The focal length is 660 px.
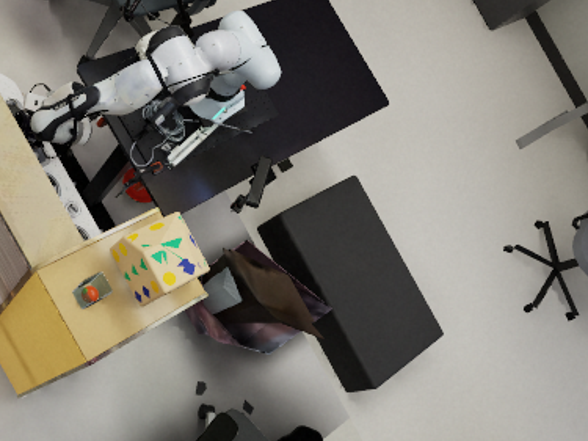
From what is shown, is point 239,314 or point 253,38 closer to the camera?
point 253,38

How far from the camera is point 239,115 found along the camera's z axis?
2.44m

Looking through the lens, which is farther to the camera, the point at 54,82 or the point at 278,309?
the point at 54,82

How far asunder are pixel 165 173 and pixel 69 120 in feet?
1.57

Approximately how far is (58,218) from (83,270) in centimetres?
15.5

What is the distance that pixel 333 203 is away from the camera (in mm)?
3186

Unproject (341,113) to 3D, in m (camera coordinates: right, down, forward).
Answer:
(0.188, -0.432, 2.732)

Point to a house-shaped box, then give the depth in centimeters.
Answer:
[157,272], 156.8 centimeters

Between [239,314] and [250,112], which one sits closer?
[250,112]

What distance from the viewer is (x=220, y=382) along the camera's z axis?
284.5 centimetres

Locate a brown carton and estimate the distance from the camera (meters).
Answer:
[261, 303], 2.446 meters

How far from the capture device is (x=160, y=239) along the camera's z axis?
1.61 m

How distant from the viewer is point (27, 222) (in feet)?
5.36

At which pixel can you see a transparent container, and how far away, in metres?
[87, 302], 1.563 metres

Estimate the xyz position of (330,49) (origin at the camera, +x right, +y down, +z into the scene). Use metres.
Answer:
(0.147, -0.712, 2.813)

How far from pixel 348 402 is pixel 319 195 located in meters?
1.00

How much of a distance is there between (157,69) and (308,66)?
109.7 cm

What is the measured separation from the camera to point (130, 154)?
213.2 centimetres

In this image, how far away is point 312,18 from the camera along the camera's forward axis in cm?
281.6

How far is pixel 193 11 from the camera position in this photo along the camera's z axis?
2778 mm
